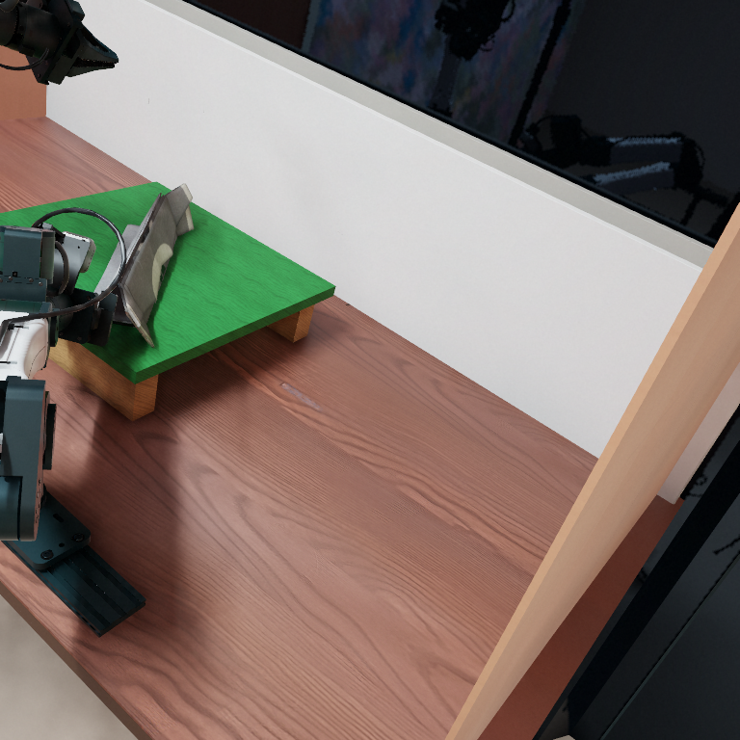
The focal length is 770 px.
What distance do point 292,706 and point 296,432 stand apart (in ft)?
1.44

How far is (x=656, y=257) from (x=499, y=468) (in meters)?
0.39

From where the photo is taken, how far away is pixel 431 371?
1.38 meters

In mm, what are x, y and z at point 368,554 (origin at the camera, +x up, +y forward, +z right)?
(-236, 989, -2)

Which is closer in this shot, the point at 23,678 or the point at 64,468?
the point at 64,468

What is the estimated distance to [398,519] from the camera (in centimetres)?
105.4

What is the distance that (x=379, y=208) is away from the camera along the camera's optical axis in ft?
4.57

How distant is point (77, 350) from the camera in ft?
3.60

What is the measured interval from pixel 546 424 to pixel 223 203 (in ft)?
2.67

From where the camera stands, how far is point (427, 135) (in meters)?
1.31

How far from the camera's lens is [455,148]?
1.28 metres

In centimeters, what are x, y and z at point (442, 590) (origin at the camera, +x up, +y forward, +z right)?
(-27.7, 97.1, 9.1)

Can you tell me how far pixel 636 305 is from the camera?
1168 mm

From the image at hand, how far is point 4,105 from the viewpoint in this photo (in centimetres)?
179.9

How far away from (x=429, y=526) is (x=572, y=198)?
0.55 meters

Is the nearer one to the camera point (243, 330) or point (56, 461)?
point (56, 461)

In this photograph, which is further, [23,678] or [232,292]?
[23,678]
